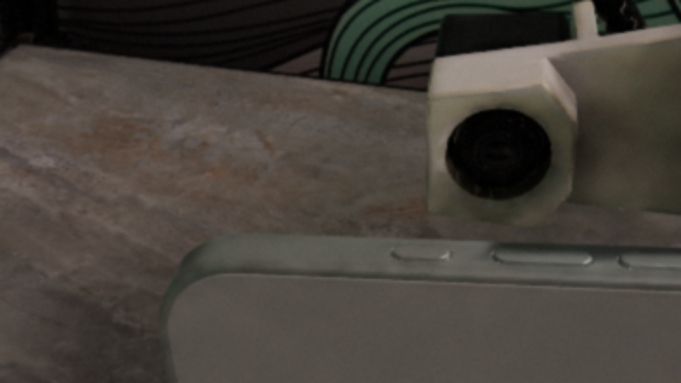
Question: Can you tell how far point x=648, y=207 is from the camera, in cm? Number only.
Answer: 22.9

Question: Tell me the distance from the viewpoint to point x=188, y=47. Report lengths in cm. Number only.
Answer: 74.3

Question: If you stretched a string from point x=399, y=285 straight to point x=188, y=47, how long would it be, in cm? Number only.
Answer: 64.8

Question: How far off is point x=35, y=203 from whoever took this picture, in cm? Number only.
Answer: 49.2

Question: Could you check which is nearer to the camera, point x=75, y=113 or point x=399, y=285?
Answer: point x=399, y=285

